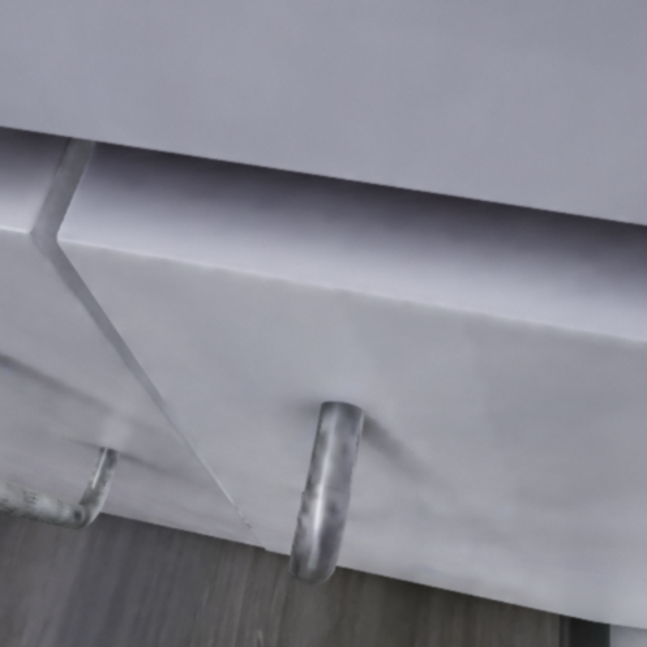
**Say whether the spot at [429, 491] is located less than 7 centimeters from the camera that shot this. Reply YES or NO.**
NO.

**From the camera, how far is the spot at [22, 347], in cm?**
About 9.5 centimeters from the camera.

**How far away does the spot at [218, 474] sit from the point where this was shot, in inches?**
The camera is 7.2 inches from the spot at [218, 474].

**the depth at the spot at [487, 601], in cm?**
Roughly 77.7 centimeters from the viewpoint.

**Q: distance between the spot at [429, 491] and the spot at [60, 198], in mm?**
Estimated: 116 millimeters.

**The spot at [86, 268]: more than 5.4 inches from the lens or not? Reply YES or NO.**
NO.

